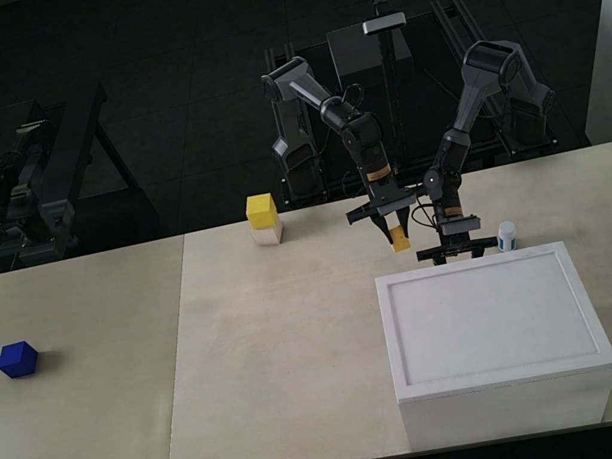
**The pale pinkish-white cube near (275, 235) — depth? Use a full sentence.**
The camera's distance to the pale pinkish-white cube near (275, 235) comes out to 155 centimetres.

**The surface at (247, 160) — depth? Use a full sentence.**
The camera's distance to the surface at (247, 160) comes out to 299 centimetres.

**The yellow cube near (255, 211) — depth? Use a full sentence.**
The camera's distance to the yellow cube near (255, 211) comes out to 151 centimetres.

